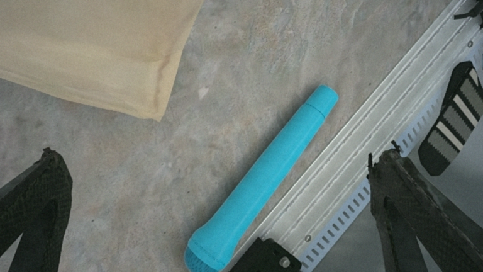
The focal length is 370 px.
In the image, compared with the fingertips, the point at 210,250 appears lower.
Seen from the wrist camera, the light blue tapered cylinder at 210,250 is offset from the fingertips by 2.5 cm left.
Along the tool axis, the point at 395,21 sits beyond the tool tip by 34.2 cm.
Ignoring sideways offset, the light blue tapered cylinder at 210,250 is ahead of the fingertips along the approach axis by 10.8 cm.
